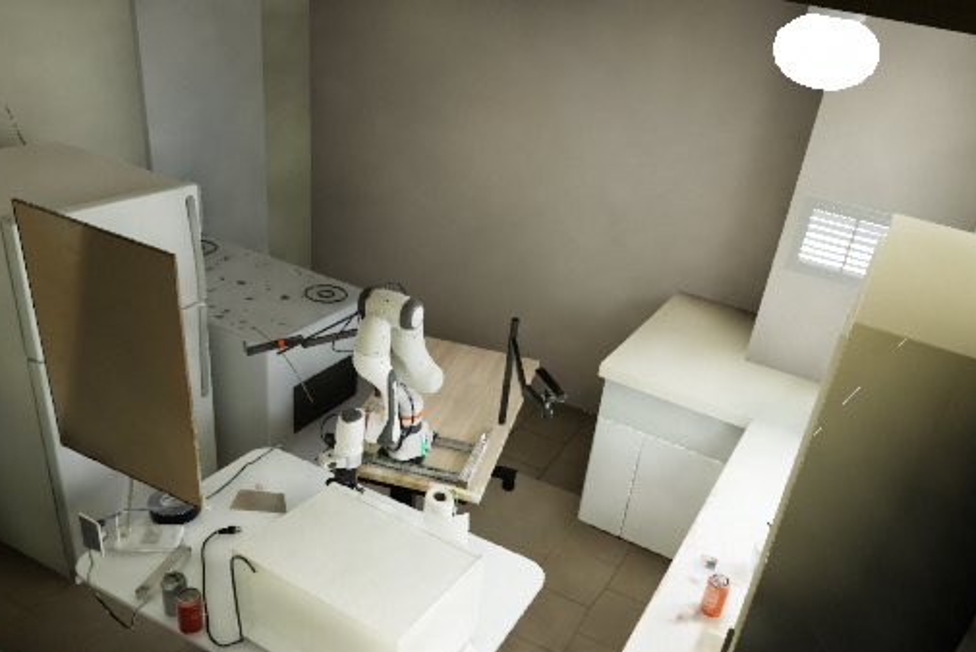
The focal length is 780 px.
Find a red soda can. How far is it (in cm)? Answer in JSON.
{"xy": [192, 598], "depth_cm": 208.5}
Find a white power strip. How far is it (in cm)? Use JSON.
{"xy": [184, 554], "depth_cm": 233.4}
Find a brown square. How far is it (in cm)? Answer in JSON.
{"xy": [261, 500], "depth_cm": 263.9}
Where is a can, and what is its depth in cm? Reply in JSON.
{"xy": [721, 589], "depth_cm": 214.3}
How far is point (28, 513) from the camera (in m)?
3.068
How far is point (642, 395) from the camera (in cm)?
346.9
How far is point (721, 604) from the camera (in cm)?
216.8
